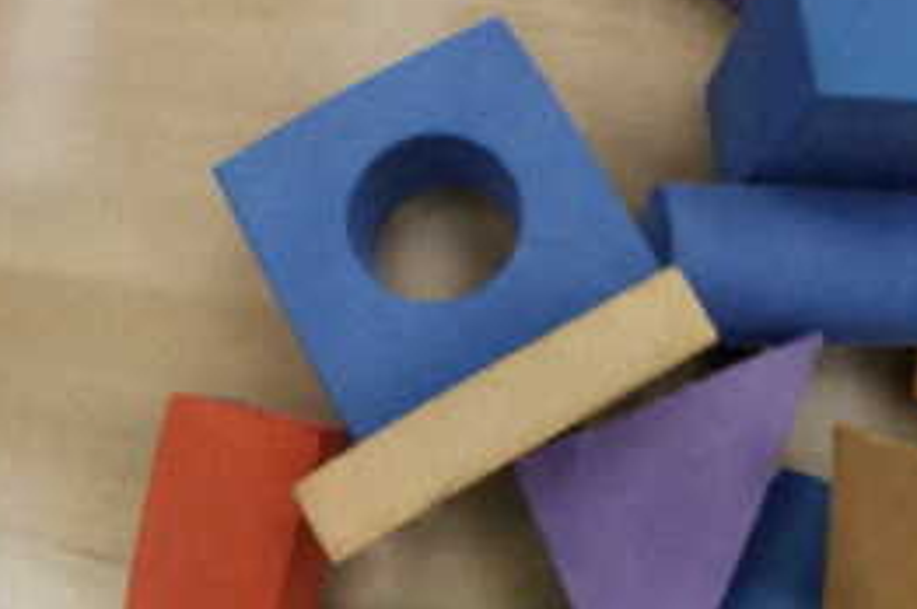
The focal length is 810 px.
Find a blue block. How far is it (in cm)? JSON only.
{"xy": [477, 124], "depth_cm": 17.0}
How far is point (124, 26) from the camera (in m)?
0.209
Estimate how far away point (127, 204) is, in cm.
20.8
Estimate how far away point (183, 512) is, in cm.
16.7
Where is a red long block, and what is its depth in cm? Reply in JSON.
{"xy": [222, 512], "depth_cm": 16.7}
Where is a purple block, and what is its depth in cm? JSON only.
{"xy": [631, 481], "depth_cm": 16.8}
